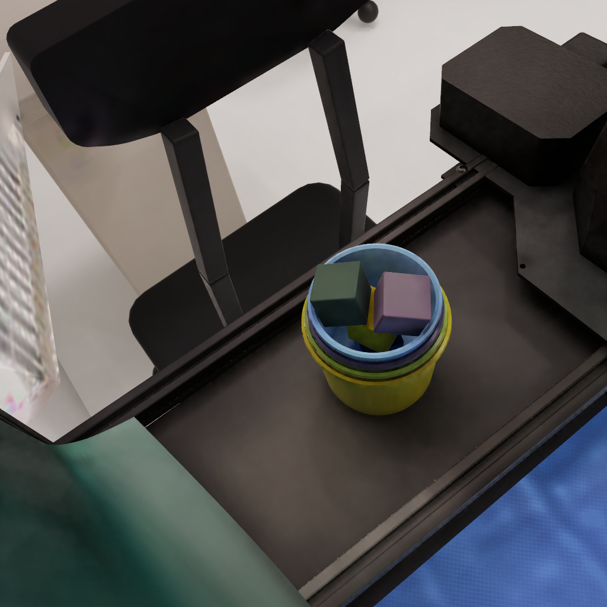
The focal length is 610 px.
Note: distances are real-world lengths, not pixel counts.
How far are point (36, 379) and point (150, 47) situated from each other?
231 millimetres

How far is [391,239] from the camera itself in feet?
1.407

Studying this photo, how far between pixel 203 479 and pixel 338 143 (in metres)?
0.331

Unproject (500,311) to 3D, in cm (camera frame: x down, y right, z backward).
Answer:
(0.5, 13.3, -41.2)

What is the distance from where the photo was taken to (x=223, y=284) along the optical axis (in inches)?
23.31

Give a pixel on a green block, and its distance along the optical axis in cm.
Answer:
(336, 306), 31.7 cm

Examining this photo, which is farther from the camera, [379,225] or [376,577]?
[379,225]

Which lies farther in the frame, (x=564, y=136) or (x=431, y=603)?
(x=564, y=136)

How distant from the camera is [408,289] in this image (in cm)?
31.0

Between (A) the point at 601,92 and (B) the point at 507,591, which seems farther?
(A) the point at 601,92

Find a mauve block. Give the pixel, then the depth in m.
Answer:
(399, 313), 0.305 m

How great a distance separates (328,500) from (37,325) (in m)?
0.228

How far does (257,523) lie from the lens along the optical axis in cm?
36.3

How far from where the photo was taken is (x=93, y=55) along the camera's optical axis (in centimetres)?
37.8

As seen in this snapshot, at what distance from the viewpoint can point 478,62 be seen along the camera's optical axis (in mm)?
447

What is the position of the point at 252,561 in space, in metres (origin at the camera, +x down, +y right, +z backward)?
(0.136, -0.027, -0.322)

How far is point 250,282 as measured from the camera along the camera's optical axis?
91.2 cm

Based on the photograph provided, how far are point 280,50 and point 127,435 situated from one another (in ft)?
0.997

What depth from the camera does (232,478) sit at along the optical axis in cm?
37.8
